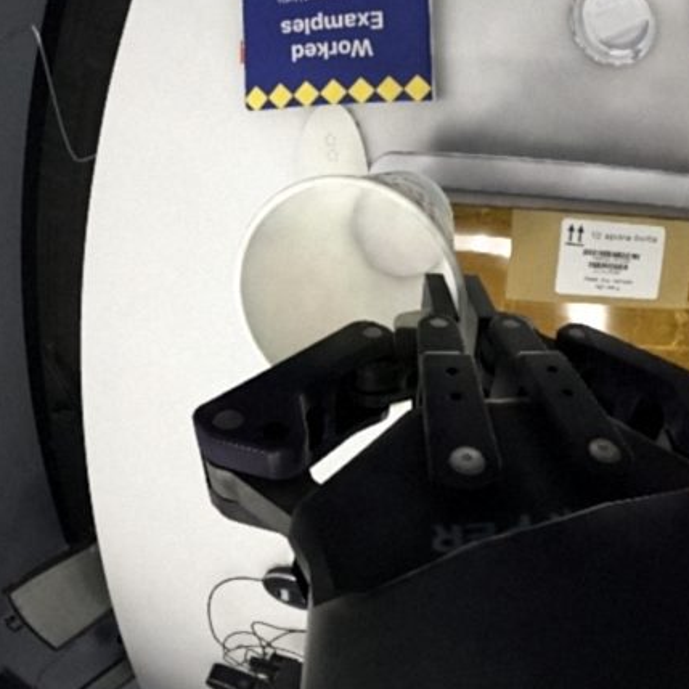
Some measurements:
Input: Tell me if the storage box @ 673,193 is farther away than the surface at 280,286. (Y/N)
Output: Y
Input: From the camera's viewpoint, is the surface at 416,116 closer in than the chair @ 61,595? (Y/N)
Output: Y
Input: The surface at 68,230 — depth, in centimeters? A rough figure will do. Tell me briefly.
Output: Around 156 cm.
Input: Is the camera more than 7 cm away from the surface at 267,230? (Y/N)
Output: Y
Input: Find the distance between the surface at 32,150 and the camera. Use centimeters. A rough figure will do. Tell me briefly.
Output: It's about 139 cm away.
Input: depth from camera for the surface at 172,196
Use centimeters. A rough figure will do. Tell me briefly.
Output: I'd estimate 53 cm.
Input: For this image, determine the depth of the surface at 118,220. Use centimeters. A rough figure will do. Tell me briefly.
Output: I'd estimate 57 cm.
